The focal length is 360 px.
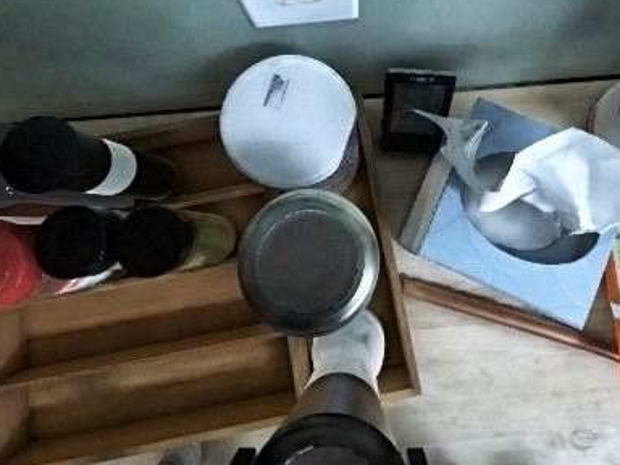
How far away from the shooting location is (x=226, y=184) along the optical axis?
1.208ft

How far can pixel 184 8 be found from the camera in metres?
0.21

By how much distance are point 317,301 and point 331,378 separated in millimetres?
55

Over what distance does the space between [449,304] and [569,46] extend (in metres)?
0.25

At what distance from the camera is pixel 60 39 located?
0.25 meters

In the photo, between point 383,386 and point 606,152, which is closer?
point 606,152

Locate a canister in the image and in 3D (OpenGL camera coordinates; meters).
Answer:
(310,142), at (0.003, 0.057, -0.214)

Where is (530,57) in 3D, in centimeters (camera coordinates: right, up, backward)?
(20.0, 15.7, -26.8)

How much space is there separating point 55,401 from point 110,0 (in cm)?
35.9

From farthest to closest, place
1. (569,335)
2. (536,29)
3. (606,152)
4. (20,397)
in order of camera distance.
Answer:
(20,397) → (569,335) → (536,29) → (606,152)

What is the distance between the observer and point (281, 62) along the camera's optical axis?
0.704 feet

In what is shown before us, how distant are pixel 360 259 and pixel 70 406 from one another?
36.1 cm

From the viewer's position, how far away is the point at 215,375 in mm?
376

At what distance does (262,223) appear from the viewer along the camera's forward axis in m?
0.17

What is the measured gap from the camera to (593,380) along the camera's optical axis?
12.81 inches

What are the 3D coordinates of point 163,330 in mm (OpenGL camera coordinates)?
(-128, -84, -383)

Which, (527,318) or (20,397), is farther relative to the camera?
(20,397)

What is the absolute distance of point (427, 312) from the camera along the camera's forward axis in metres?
0.35
